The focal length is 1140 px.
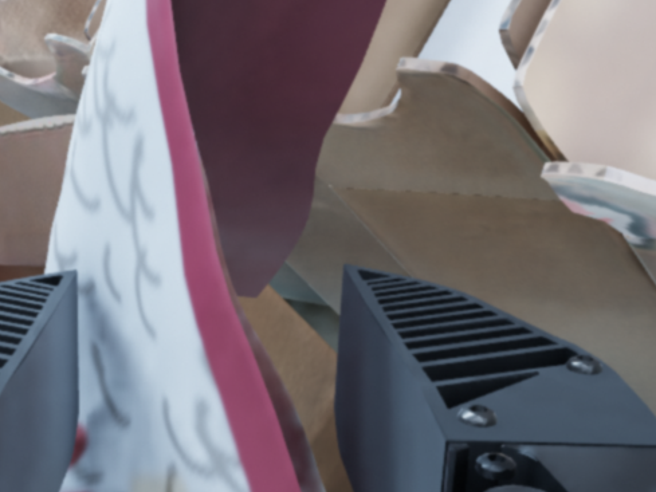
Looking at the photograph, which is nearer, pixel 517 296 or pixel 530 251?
pixel 530 251

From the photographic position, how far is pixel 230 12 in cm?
18.5

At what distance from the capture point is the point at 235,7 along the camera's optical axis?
0.18 metres

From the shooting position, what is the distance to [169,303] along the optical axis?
0.14 m

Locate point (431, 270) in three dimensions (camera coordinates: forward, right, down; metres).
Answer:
(0.393, 0.035, 0.008)

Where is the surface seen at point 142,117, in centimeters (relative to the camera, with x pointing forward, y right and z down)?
(14.6, -2.4, -1.7)

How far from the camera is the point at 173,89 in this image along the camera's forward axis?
139mm

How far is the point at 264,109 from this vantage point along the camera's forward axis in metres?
0.20

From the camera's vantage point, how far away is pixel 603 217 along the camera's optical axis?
28.5 cm

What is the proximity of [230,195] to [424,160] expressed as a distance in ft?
0.38

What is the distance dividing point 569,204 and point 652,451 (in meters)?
0.17

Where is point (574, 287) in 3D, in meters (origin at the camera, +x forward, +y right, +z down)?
(0.348, 0.073, 0.013)

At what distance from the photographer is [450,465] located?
0.354 feet

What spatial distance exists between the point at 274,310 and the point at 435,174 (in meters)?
0.09

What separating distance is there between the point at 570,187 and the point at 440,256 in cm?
11.9

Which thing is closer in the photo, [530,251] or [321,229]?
[530,251]

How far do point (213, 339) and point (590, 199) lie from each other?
0.503 feet

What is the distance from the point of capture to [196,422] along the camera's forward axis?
0.467 ft

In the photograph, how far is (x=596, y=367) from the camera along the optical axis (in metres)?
0.13

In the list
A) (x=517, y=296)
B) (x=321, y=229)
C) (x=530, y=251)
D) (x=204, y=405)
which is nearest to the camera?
(x=204, y=405)

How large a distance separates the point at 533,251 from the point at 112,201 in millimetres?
207

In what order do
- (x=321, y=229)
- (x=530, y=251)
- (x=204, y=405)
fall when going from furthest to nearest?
(x=321, y=229) > (x=530, y=251) > (x=204, y=405)
